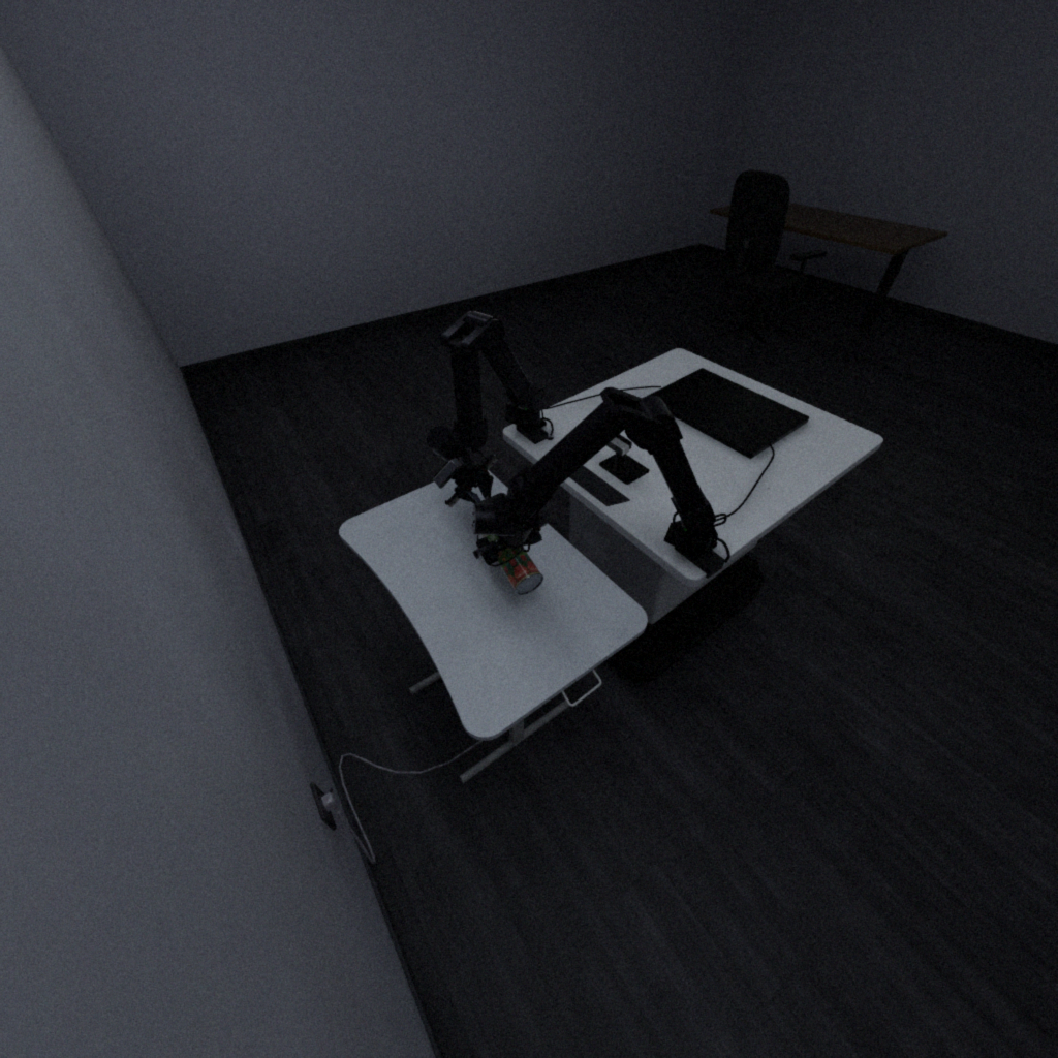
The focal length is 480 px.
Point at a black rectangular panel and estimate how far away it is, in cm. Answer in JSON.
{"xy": [738, 422], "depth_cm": 134.5}
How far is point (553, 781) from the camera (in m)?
1.413
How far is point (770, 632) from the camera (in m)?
1.776
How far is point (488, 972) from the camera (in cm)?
111.8
